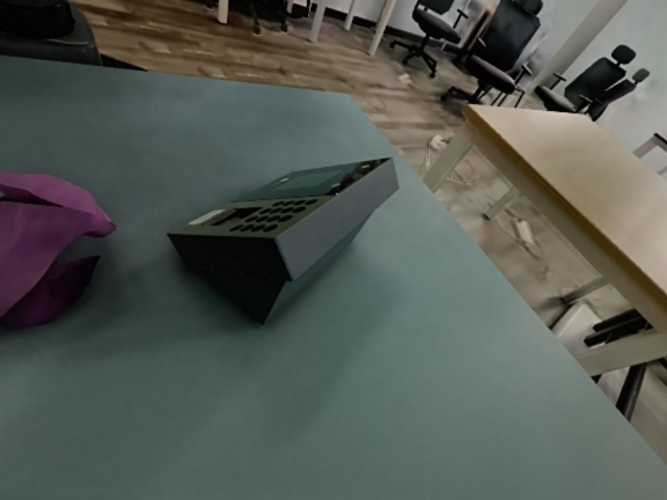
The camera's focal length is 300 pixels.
- Estimate the camera's range to the purple cloth at (12, 273).
- 178 millimetres
- The spot at pixel (53, 247) — depth?
- 186 millimetres
- depth from camera for the spot at pixel (285, 184)
- 282 millimetres
- Estimate the camera's range to the spot at pixel (30, 277).
- 183 millimetres
- Not the pixel distance, the real one: how far is the spot at pixel (0, 242) from the purple cloth at (12, 273)?
- 19 millimetres
- Is the spot at pixel (0, 242) less than 120 millimetres away from where the picture was taken? Return a boolean.
- false
- Please verify whether the lens is less than 100 millimetres from the spot at pixel (4, 203). Return a boolean.
- false
